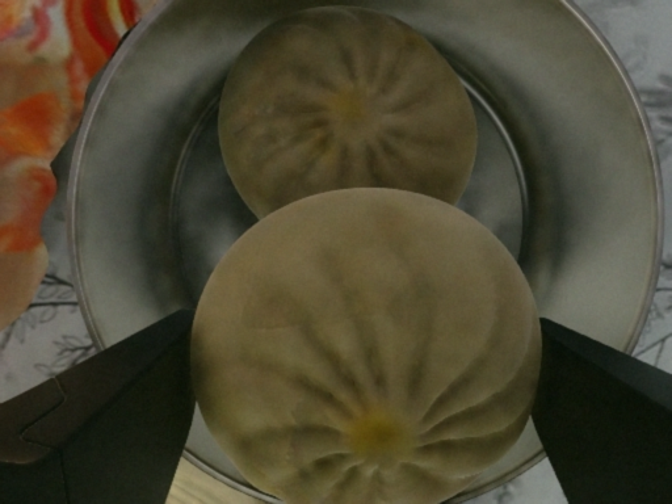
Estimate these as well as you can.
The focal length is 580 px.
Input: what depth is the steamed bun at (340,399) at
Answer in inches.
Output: The distance between the lens and the steamed bun at (340,399) is 3.2 inches.
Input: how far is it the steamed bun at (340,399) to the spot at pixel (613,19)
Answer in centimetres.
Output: The spot at pixel (613,19) lies at a distance from the steamed bun at (340,399) of about 14.2 centimetres.
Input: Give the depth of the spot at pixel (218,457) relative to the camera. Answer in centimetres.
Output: From the lens, the spot at pixel (218,457) is about 11.2 centimetres away.
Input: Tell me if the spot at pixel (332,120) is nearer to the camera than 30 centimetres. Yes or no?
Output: yes
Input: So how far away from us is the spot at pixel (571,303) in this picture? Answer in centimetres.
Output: The spot at pixel (571,303) has a depth from the camera of 13.5 centimetres.
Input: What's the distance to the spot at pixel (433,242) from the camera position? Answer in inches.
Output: The spot at pixel (433,242) is at a depth of 3.3 inches.
